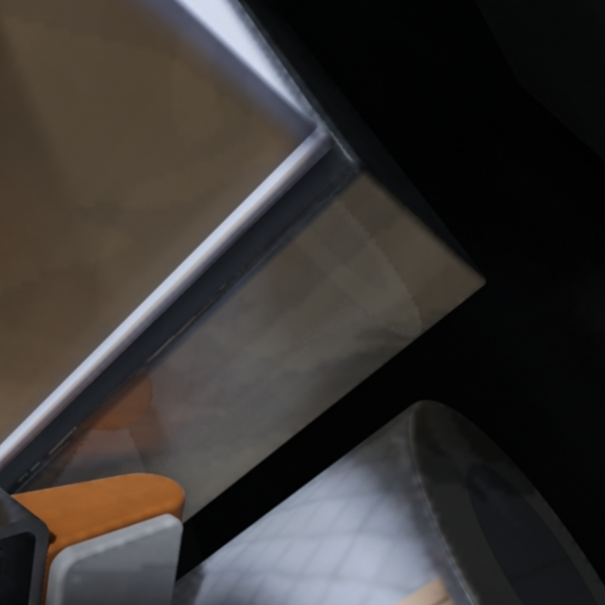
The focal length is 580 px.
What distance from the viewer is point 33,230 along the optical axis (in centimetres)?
7.6

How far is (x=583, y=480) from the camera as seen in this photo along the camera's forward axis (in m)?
0.20

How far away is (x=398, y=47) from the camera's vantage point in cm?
23.2

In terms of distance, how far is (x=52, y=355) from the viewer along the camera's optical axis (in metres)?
0.09

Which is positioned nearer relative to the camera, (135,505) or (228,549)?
(135,505)

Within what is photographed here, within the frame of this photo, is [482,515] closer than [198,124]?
No

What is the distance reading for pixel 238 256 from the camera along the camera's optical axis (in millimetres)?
97

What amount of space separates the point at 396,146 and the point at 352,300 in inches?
6.83

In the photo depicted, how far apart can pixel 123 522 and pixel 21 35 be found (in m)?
0.07

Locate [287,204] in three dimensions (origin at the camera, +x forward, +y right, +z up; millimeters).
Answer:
(94, -2, 15)

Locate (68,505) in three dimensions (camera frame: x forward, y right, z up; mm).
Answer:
(102, -40, -35)

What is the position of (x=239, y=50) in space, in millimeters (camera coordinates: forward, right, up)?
(69, -7, 29)

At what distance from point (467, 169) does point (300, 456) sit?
0.16 meters

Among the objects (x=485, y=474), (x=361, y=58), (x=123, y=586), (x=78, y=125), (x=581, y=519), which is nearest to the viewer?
(x=78, y=125)

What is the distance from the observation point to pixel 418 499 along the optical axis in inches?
3.71

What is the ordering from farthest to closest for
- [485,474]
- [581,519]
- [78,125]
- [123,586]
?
[581,519]
[485,474]
[123,586]
[78,125]

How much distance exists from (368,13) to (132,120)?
6.90 inches

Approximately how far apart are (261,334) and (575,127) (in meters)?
0.19

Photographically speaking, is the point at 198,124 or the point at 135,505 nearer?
the point at 198,124

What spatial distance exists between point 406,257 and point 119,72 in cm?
6.2

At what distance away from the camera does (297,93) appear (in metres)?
0.09

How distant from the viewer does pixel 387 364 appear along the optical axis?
265 mm

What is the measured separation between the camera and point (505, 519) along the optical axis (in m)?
0.12
